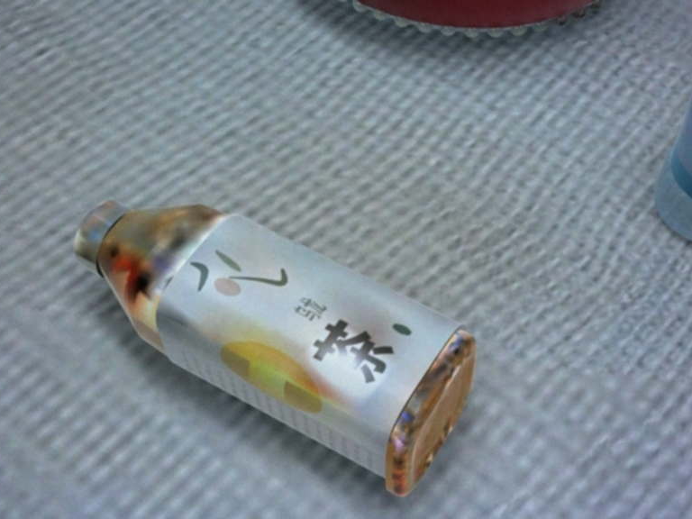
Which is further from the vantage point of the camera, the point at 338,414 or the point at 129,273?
the point at 129,273

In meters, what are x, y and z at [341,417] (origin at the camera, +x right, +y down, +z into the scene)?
(-0.002, 0.059, 0.429)

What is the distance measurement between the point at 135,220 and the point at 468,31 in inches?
9.06

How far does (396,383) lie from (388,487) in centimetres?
4.8

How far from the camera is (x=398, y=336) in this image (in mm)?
435

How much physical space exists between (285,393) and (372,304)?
1.88 inches

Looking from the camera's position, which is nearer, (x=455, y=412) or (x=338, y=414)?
(x=338, y=414)

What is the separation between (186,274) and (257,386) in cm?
5.2

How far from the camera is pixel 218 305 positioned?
0.445 meters

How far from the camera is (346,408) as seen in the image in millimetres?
425

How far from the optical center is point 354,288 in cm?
44.8

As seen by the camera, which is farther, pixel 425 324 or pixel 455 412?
pixel 455 412

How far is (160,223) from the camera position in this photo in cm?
47.3

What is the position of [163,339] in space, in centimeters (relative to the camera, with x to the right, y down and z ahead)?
(-7.3, 3.2, 46.5)

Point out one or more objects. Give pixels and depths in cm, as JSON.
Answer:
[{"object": "drink bottle", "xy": [287, 323], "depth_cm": 43.9}]

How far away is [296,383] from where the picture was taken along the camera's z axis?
432 mm

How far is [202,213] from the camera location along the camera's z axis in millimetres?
473

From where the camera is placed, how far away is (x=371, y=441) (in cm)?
42.8
